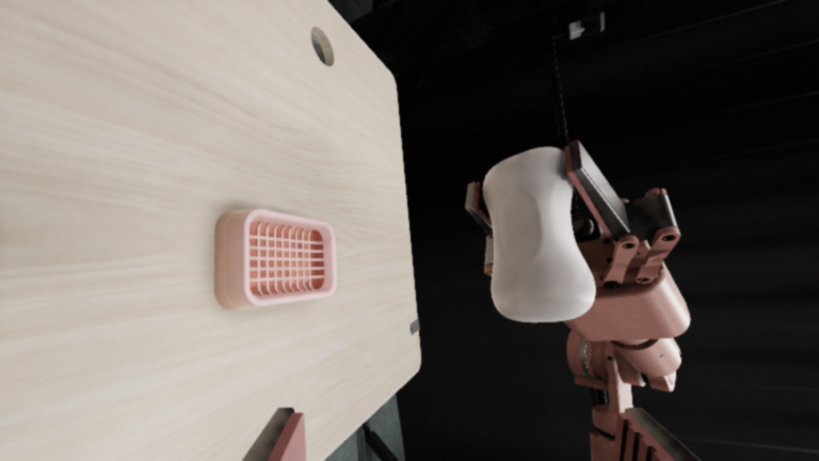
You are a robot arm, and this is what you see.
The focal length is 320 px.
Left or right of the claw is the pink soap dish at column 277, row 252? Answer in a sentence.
The side of the gripper that the pink soap dish is on is the left.
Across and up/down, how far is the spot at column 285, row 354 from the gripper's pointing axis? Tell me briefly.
It's 13.7 cm left and 10.1 cm down.
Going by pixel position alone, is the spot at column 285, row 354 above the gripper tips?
Yes.
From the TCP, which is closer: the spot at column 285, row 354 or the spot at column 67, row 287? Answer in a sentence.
Between the spot at column 285, row 354 and the spot at column 67, row 287, the closer to the fingers is the spot at column 67, row 287.
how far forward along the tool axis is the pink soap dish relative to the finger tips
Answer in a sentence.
Along the gripper's pointing direction, the pink soap dish lies ahead of the fingertips by 22.9 cm.
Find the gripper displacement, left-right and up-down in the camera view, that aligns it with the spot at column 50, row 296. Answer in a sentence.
Before approaching the spot at column 50, row 296, the arm must first move 20.9 cm left and 0.7 cm up.
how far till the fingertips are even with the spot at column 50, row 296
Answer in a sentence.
The approach depth from the fingertips to the spot at column 50, row 296 is about 7.9 cm.
